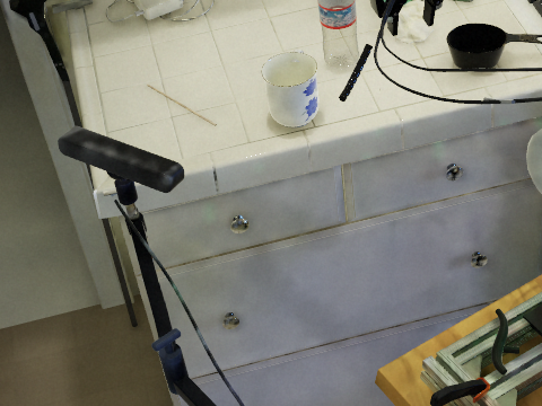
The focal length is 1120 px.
Could you estimate how far the black container at (x=468, y=38) is from the camera?
=> 193 cm
Can you measure the black container at (x=468, y=38) to the clear plastic water bottle at (x=338, y=14)?
=> 24 cm
Which is closer: the spot at pixel (x=50, y=220), the clear plastic water bottle at (x=338, y=14)?
=> the clear plastic water bottle at (x=338, y=14)
Depth of the spot at pixel (x=58, y=84) minus depth of the spot at pixel (x=212, y=173)?
=> 55 cm
What's the depth to the spot at pixel (x=422, y=169)?
=> 192 cm
Estimate how far from the lens the white mug at (x=295, y=91) is.
=> 177 cm
Does the camera see the spot at pixel (x=498, y=327) at a greater distance than the spot at pixel (x=370, y=201)? Answer yes or no.
=> no
Compute the depth of the spot at pixel (x=202, y=323) in camera coordinates.
=> 205 cm
